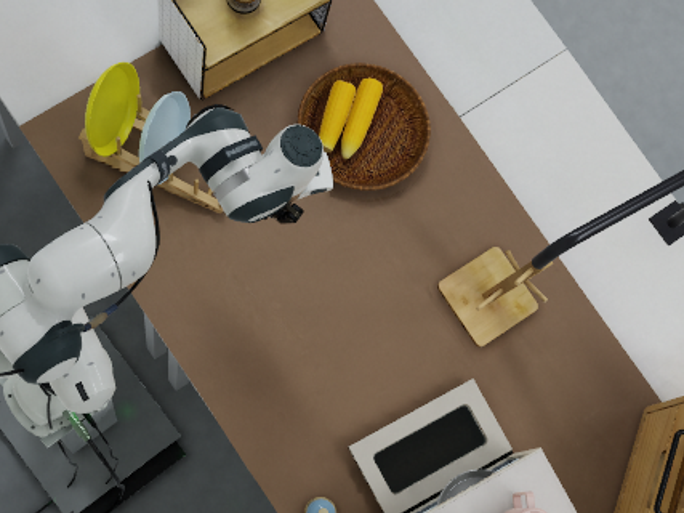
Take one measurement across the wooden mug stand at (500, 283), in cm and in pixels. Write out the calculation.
Actual size ≈ 16.0 cm
Opposite edges: (481, 255), (523, 318)
Size in pixels = √((523 - 481)² + (318 - 255)²) = 76 px
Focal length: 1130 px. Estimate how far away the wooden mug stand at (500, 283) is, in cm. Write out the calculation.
Depth = focal length × actual size / size in pixels = 1130 × 16.0 / 76 = 237.9 cm
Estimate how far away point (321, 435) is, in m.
2.266
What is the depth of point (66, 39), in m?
2.370
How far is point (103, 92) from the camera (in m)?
2.139
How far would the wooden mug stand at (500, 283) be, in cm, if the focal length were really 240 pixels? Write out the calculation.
Depth = focal length × actual size / size in pixels = 240 × 16.0 / 76 = 50.5 cm
